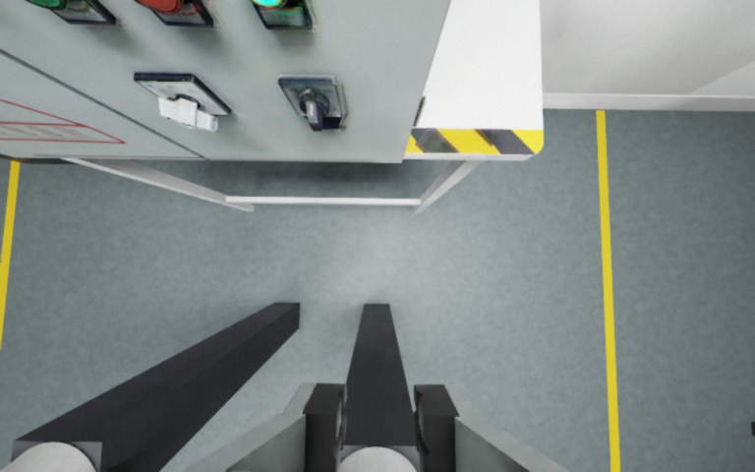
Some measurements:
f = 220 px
[request] Across and up/down, how far is the spot at pixel x=14, y=95 from where the TCP is pointing in mm?
[reply] left: 352mm, up: 202mm
[request] How far should the end effector advance along its axis to be level with the spot at pixel x=14, y=95 in mm?
[reply] 116mm
[request] If the hand keeps moving straight where it points, how far until the fingertips are level with the spot at pixel x=222, y=158 in mm?
[reply] 265mm
[request] For the fingers to point straight at the spot at pixel x=226, y=34, how much horizontal and vertical travel is needed in mm?
[reply] left: 103mm, up: 197mm
[request] What direction, left or right, puts the gripper in line with the spot at pixel x=222, y=158?
[reply] left
[request] Does the TCP fall short of the spot at pixel x=226, y=34 after 30mm along its heading? Return a boolean.
[reply] true
[request] For the spot at pixel x=222, y=158, give the up-or-down offset from the gripper's boresight in the wrist image. (in mm)
[reply] up: 204mm
